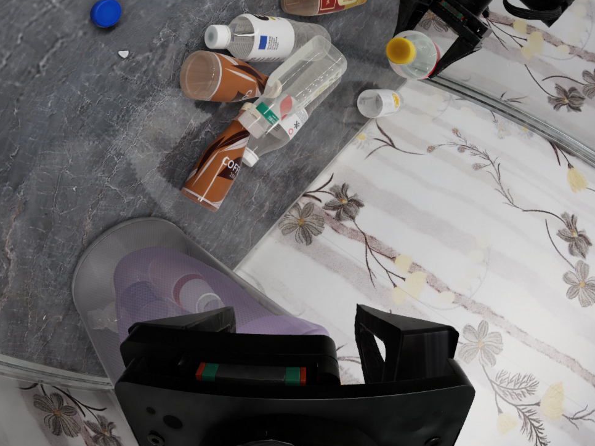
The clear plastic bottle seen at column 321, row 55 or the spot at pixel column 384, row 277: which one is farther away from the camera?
the spot at pixel column 384, row 277
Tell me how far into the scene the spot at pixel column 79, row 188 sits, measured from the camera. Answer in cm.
around 32.2 cm
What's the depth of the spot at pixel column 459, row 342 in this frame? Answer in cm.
around 55.2 cm
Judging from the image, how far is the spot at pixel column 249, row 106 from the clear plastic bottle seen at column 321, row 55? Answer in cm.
around 12.9 cm
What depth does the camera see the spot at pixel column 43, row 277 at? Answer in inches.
around 12.8 in
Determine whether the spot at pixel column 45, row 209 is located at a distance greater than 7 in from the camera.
yes
